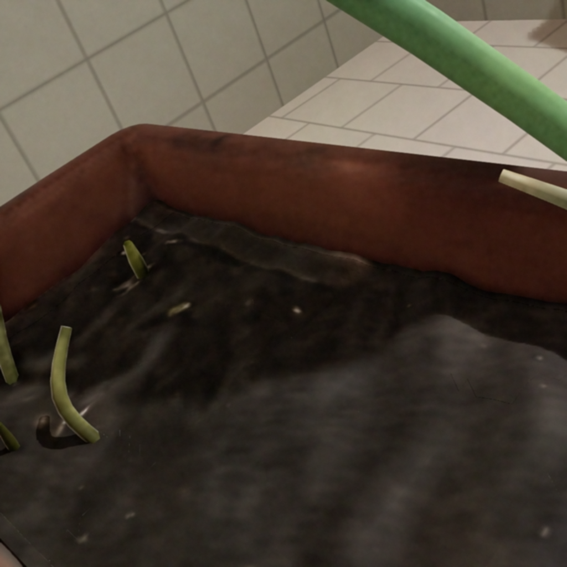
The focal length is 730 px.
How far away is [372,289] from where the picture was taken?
0.203 m

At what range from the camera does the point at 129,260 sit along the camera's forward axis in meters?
0.243

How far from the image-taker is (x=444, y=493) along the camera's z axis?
14.6cm

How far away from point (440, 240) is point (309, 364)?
4.7 centimetres

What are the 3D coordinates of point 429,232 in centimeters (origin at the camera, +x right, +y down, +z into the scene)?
(3.8, -1.3, 19.1)

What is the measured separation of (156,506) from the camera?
0.166 meters

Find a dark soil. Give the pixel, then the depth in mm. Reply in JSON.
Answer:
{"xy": [431, 500], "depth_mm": 145}

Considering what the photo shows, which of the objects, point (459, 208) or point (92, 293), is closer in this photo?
point (459, 208)

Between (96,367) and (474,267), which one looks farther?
(96,367)

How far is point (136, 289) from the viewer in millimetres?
243

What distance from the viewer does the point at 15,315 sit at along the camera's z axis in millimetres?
254

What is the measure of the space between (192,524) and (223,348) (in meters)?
0.058

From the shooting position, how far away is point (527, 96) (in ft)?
0.246

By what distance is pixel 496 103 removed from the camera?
0.076 m

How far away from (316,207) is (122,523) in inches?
4.07

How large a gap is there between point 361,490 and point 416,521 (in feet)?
0.042

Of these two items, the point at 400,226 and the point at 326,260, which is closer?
the point at 400,226

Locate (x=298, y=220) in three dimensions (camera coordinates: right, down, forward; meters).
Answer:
(0.005, -0.020, 0.228)
